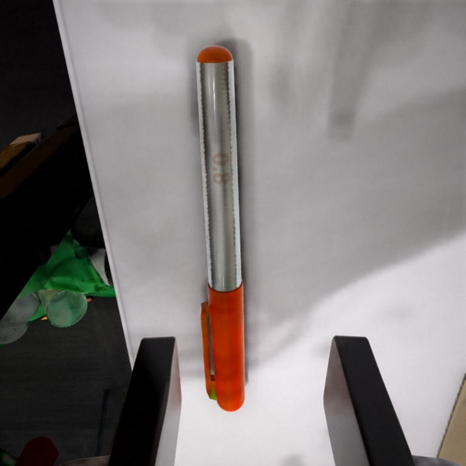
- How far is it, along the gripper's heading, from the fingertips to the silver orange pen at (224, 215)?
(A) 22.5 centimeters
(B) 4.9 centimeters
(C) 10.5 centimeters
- B
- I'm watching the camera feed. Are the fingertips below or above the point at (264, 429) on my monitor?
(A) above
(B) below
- A
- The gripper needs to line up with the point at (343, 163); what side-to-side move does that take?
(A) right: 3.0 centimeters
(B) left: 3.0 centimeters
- A
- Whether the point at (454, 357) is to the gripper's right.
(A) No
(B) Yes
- B
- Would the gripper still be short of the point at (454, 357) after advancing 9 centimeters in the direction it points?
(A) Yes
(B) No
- B
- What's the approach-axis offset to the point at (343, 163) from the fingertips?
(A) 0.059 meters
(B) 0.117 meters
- A
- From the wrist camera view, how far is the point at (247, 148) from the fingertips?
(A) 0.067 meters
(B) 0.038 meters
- A
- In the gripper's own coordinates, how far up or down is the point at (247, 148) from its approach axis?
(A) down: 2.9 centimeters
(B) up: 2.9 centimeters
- B
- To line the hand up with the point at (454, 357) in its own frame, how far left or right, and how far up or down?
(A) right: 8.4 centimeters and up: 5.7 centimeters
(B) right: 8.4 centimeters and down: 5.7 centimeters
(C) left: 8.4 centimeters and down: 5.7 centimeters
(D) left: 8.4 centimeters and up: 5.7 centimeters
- B
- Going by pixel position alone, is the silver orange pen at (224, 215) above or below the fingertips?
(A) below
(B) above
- B
